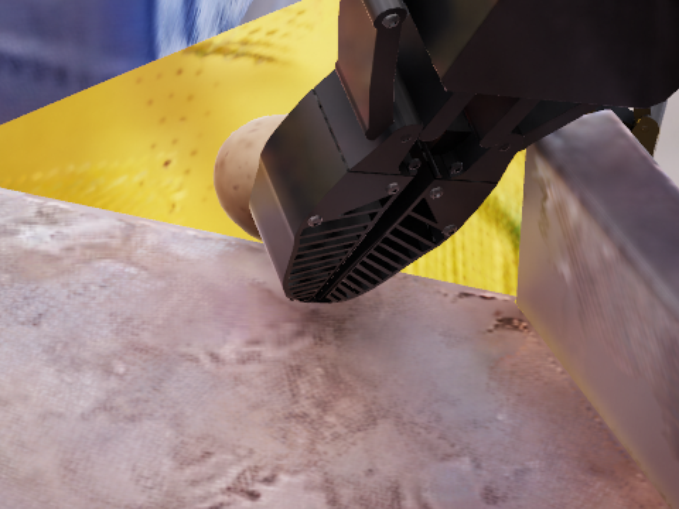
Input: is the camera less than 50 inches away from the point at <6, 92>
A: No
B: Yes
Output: A
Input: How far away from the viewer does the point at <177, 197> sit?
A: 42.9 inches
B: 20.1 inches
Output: A
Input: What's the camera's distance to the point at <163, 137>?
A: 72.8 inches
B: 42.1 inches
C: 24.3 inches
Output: B
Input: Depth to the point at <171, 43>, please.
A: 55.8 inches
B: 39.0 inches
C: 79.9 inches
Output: C
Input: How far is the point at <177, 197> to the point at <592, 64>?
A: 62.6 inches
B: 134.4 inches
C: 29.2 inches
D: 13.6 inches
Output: D
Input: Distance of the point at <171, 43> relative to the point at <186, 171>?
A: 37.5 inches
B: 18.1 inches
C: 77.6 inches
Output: A
